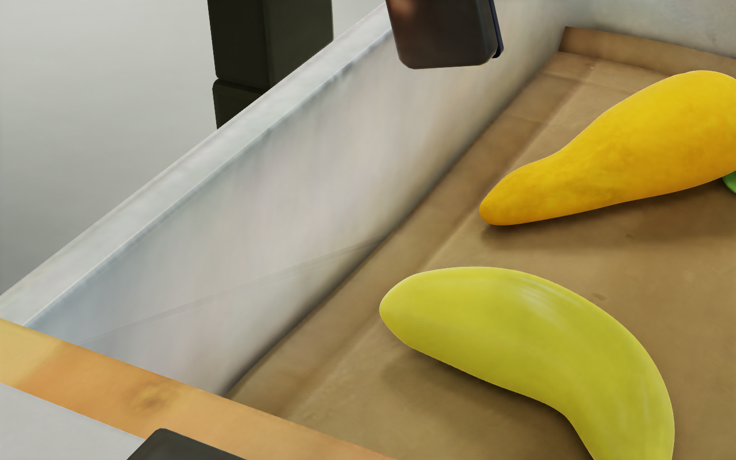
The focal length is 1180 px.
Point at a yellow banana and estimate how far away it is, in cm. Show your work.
Location: (584, 364)
Endpoints: (417, 273), (674, 431)
Size in the image = √((674 - 417)² + (431 - 273)²) = 302 px
Real size ≈ 7.8 cm
Distance = focal length × real size / size in the image = 1180 × 7.8 / 302 = 30.5 cm
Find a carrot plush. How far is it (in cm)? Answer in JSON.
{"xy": [628, 159], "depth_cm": 38.3}
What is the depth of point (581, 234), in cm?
39.0
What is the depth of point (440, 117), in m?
0.404
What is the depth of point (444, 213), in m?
0.397
